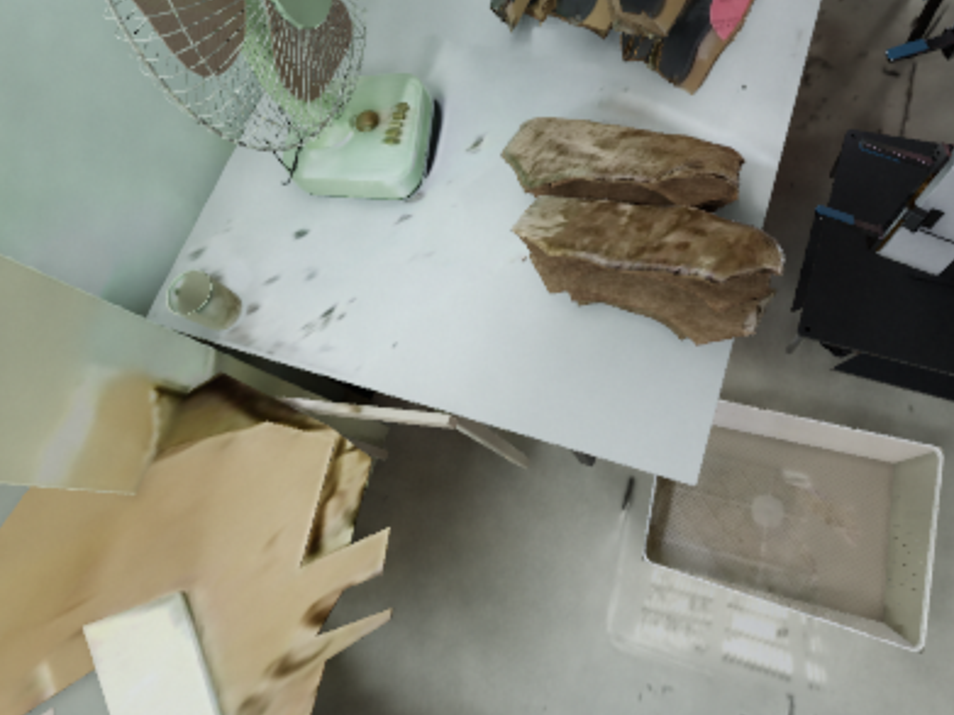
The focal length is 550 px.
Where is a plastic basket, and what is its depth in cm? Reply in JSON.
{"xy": [813, 508], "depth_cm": 139.1}
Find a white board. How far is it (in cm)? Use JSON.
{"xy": [164, 679], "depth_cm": 76.5}
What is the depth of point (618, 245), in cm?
75.5
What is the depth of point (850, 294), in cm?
125.1
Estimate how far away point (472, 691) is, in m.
1.391
